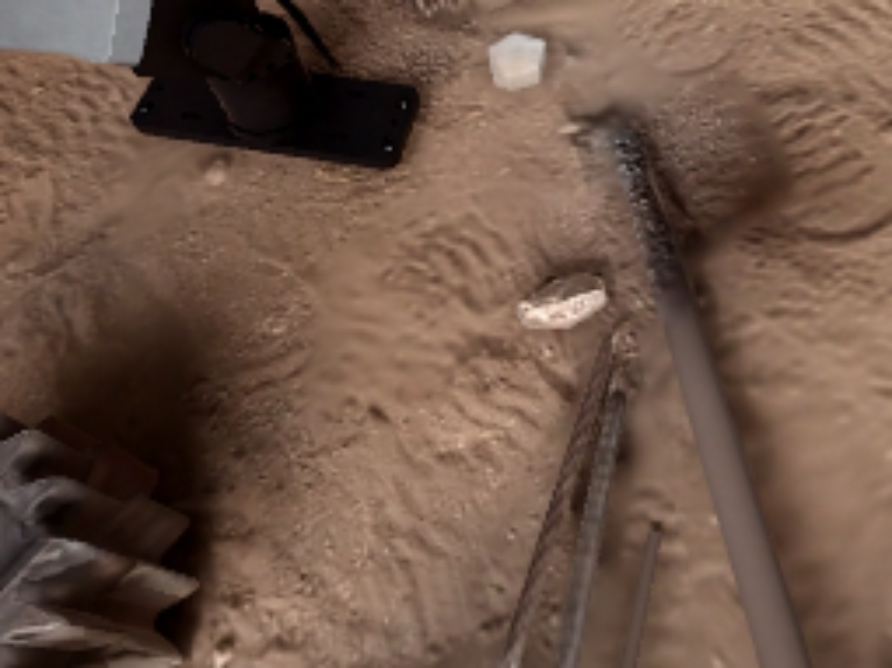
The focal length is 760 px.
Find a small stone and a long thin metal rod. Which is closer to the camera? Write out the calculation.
Small stone: at (568, 295), depth: about 44.8 cm
Long thin metal rod: at (771, 596), depth: about 32.4 cm
Depths: 32.4 < 44.8
Closer: long thin metal rod
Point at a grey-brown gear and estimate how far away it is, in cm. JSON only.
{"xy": [8, 515], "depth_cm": 31.0}
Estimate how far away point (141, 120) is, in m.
0.542
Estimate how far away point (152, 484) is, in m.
0.421
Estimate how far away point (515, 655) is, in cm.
32.7
